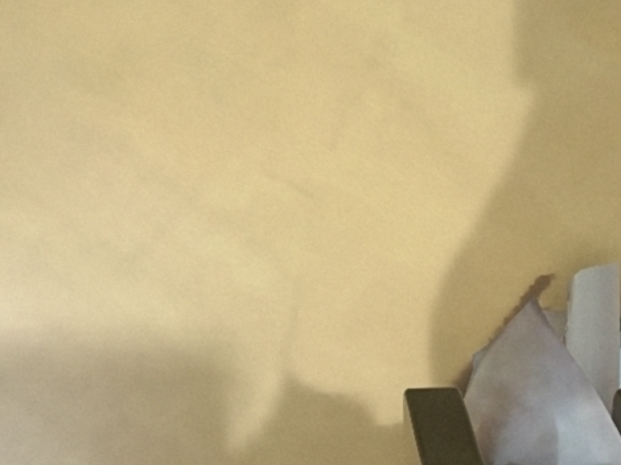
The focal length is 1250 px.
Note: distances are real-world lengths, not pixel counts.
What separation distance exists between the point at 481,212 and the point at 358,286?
0.093 feet

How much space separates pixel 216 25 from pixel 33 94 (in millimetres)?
37

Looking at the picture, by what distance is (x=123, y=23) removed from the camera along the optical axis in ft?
0.758

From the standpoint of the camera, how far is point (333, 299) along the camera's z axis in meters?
0.248

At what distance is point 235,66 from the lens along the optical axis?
0.769 ft

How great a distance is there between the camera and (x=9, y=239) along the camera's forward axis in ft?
0.795

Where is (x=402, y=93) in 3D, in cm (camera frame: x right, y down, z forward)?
(1.7, -2.7, 23.7)

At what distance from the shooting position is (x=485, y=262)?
24.7 cm

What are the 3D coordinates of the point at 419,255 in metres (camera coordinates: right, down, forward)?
(0.021, 0.005, 0.247)

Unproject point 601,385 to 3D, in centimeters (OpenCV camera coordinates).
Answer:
(4.8, 2.5, 20.7)

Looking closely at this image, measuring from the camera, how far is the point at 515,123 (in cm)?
24.0

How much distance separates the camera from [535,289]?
25.0 cm

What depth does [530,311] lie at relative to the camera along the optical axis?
16.9 centimetres

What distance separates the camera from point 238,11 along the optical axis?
23.1cm
